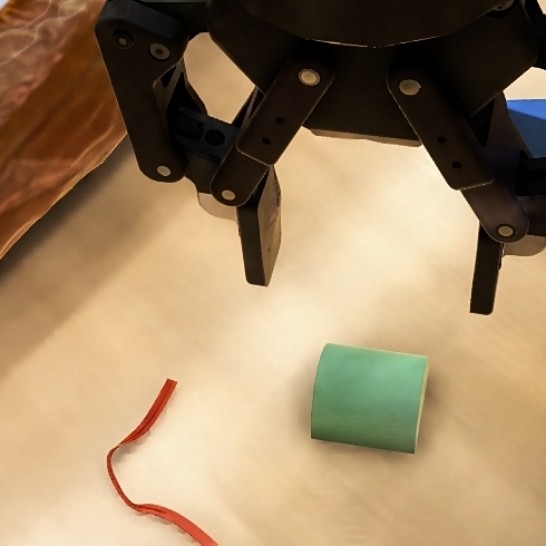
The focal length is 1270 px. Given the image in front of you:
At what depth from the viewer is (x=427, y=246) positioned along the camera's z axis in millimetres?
489

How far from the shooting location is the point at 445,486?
422 mm

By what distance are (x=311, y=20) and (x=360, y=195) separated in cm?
23.7

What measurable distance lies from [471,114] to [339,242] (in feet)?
0.579

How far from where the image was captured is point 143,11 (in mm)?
322

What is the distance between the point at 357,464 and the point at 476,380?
0.054 meters

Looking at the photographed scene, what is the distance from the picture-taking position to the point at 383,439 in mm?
429

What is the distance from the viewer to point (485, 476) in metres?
0.424

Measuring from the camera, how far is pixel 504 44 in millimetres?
300

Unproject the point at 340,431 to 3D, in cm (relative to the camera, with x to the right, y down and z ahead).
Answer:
(2.3, 5.4, 43.2)

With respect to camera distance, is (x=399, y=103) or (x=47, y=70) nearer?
(x=399, y=103)

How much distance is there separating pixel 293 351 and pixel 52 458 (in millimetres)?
93

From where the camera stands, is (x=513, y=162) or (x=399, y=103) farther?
(x=513, y=162)

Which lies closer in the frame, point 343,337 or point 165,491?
point 165,491

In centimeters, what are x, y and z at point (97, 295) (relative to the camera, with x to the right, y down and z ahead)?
(-6.7, 0.9, 48.3)

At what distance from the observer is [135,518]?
1.383 feet

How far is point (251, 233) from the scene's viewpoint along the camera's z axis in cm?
37.3
